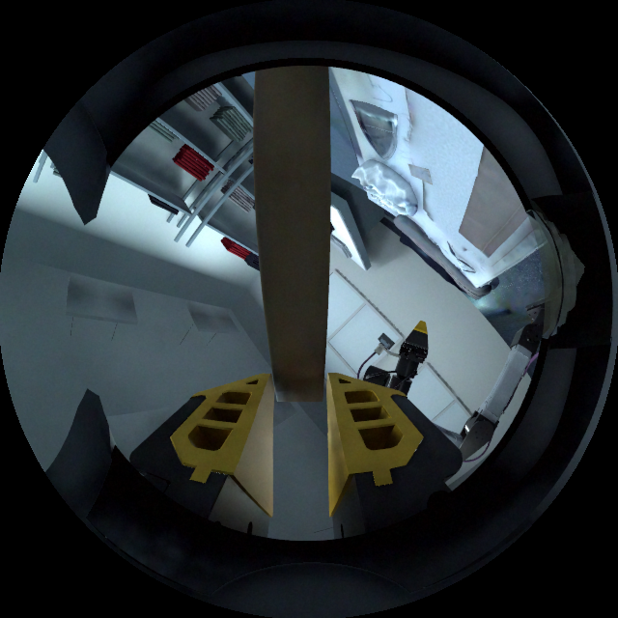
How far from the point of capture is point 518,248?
0.33 meters

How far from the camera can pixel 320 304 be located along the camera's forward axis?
0.250 feet

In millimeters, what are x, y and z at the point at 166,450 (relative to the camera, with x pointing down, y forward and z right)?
(33, 34, -33)

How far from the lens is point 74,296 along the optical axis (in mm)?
844

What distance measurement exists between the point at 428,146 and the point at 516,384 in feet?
1.97

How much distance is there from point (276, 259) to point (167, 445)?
0.06 m

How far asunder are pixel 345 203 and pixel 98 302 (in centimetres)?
200.5

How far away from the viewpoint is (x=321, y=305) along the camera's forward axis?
0.08 metres

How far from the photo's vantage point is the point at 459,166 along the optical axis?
318 millimetres

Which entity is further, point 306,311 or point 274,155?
point 306,311

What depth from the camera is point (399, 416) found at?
5.2 centimetres

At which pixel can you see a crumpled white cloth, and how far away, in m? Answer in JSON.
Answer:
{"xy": [385, 189], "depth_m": 0.588}

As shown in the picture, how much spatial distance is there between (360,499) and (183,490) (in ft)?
0.11

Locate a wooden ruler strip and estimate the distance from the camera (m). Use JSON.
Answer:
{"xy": [285, 114], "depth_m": 0.045}

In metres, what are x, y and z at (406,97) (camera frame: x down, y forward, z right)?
(-0.431, 0.249, 0.198)

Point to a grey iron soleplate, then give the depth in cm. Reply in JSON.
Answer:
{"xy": [381, 129], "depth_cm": 40.3}

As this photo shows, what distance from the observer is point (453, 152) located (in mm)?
296

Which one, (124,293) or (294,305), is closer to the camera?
(294,305)

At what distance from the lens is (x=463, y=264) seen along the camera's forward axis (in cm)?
63.2

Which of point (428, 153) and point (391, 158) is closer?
point (428, 153)
